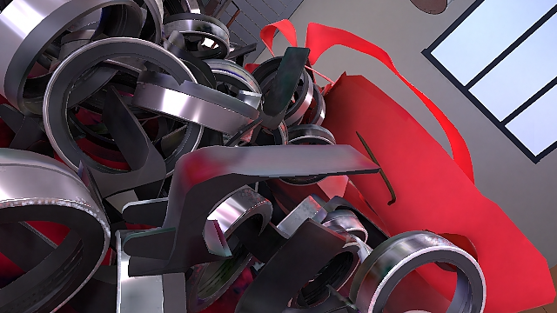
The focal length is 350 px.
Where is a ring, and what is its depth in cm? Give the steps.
Position in the image: (412, 256)
Edges: (384, 241), (384, 307)
Size in the image = 307 - 241 = 66 px
Actual size ~ 3.2 cm
Depth = focal length * actual size / size in the image = 350 * 3.2 / 66 = 17.0 cm
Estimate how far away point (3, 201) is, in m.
0.08
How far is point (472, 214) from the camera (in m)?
0.36
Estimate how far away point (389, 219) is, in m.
0.42
